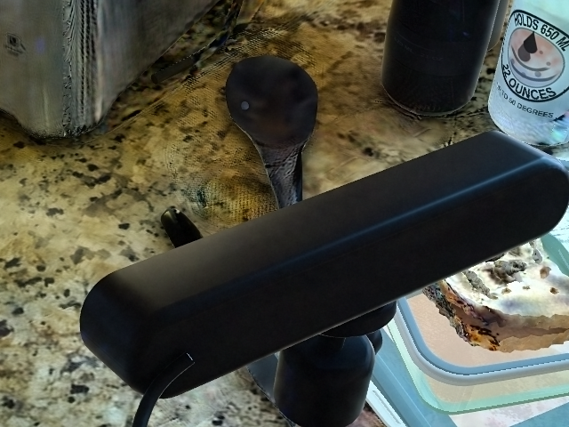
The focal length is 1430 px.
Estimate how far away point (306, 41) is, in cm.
107.8
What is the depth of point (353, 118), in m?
1.018
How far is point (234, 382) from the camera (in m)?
0.834
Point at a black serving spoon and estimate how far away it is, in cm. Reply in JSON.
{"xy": [268, 113], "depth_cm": 100.9}
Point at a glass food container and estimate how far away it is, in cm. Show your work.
Position in the image: (532, 375)
Edge pixels: (392, 337), (559, 396)
Apparent size = sqrt((559 - 392)^2 + (396 - 337)^2) = 177 px
Physical size ≈ 10.2 cm
Depth = focal length * physical size / apparent size = 1430 * 10.2 / 177 = 82.4 cm
